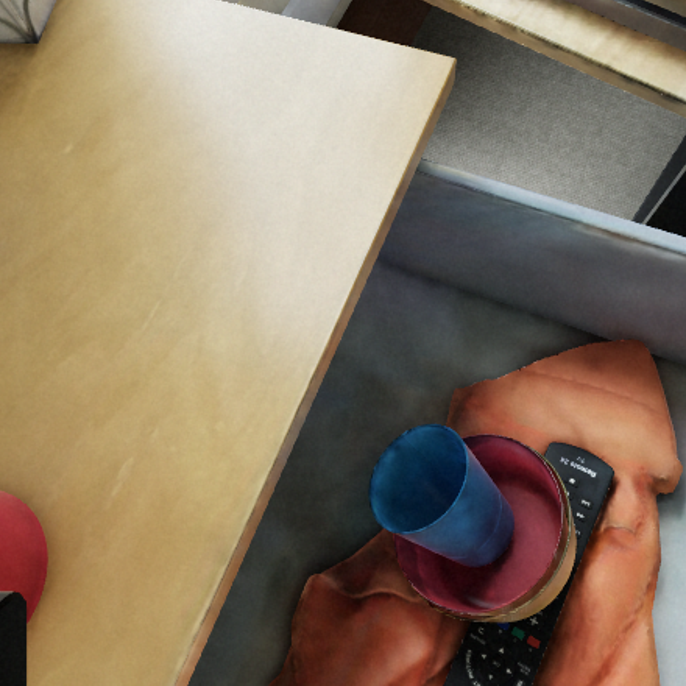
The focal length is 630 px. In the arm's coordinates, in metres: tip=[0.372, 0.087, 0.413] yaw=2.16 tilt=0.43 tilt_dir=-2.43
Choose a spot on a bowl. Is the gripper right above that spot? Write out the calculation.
Bowl: pixel (521, 613)
Spot straight below the gripper: (393, 601)
Gap right in the picture ≈ 0.079 m
Gap up in the picture ≈ -0.006 m
Picture right, in the arm's axes = (cos(yaw), sin(yaw)) = (cos(2.16), sin(2.16)) = (-0.556, 0.831)
Picture up, in the arm's axes = (-sin(yaw), cos(yaw)) = (-0.831, -0.556)
Move = gap right * picture right + gap up * picture up = 0.079 * (-0.556, 0.831) + (-0.006) * (-0.831, -0.556) = (-0.039, 0.069) m
Target = tip + move = (0.372, 0.087) + (-0.039, 0.069) = (0.333, 0.156) m
Length of the move = sqrt((-0.039)^2 + 0.069^2) = 0.079 m
Lined up (within 0.02 m)? 0.079 >= 0.02, so no
